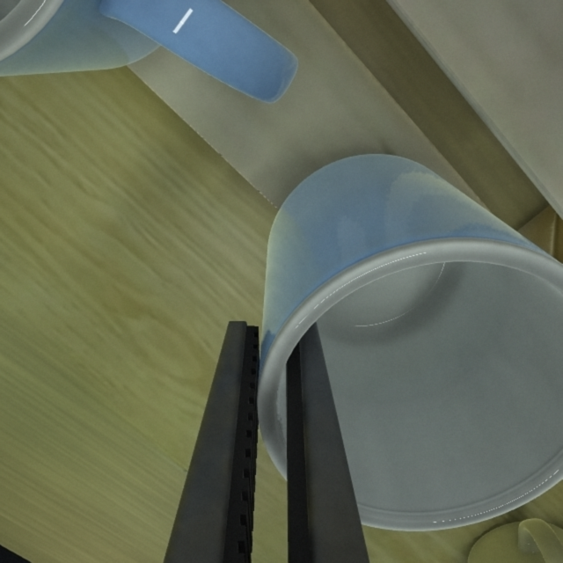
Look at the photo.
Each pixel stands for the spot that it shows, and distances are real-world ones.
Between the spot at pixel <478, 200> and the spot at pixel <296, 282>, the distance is 0.12 m.
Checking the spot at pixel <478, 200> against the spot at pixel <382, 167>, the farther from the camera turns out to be the spot at pixel <478, 200>.
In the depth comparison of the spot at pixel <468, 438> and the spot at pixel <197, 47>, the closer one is the spot at pixel <197, 47>.
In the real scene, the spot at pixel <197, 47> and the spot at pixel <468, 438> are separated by 0.12 m, point to point.
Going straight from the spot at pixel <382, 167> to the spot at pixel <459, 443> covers 0.09 m.
